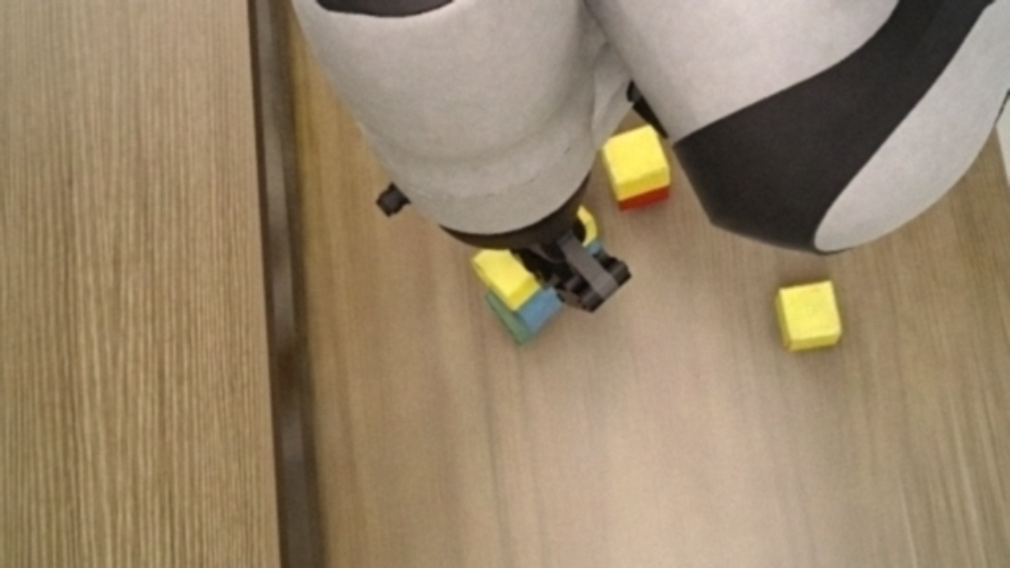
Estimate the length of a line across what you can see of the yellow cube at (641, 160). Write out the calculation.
Actual size ≈ 3.3 cm
Edges: (607, 171), (664, 153)
Size in the image = √((664 - 607)² + (171 - 153)²) = 60 px
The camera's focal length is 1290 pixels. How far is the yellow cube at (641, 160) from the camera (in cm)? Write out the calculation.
Distance = focal length · actual size / size in the image = 1290 · 3.3 / 60 = 71.0 cm
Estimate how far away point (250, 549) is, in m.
0.612
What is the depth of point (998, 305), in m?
0.725
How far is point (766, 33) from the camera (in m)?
0.355
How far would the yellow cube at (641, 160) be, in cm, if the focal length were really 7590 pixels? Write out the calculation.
Distance = focal length · actual size / size in the image = 7590 · 3.3 / 60 = 417.4 cm
